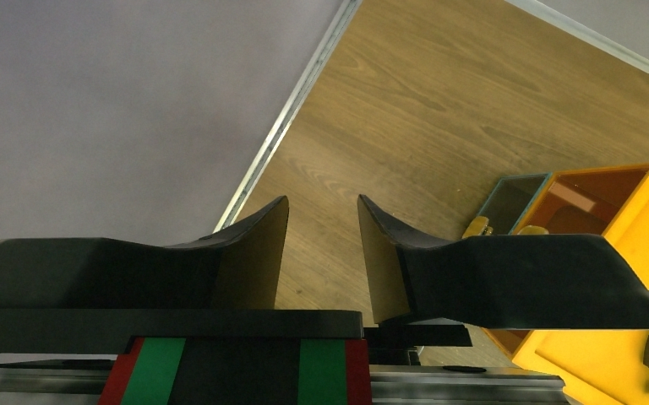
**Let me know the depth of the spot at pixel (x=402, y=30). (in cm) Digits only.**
28.9

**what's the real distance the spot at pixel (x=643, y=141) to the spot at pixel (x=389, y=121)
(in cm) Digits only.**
30.4

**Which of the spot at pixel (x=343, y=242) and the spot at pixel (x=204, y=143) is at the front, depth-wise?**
spot at pixel (x=204, y=143)

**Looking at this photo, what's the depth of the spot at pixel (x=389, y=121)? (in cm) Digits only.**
29.8

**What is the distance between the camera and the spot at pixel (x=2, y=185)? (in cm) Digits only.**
13.5

